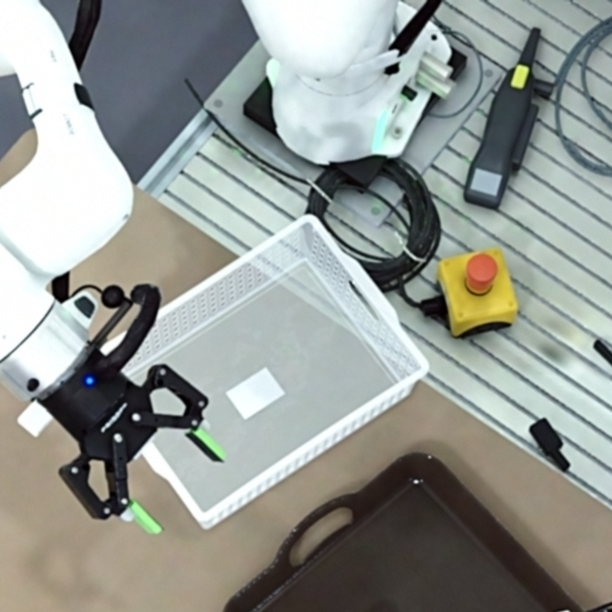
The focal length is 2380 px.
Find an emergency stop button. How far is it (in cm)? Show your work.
Position in the image: (483, 292)
Endpoints: (422, 305), (512, 285)
Size in the image = √((512 - 422)² + (305 - 285)²) = 92 px
Real size ≈ 10.2 cm
Depth = focal length × real size / size in the image = 2380 × 10.2 / 92 = 263.9 cm
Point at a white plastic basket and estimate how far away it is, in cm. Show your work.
Position in the image: (296, 346)
Endpoints: (201, 282), (317, 455)
Size in the image = √((317 - 201)² + (455 - 282)²) = 208 px
Real size ≈ 21.5 cm
Depth = focal length × real size / size in the image = 2380 × 21.5 / 208 = 246.0 cm
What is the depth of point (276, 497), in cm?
246.2
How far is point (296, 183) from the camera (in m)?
2.732
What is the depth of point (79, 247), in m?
2.122
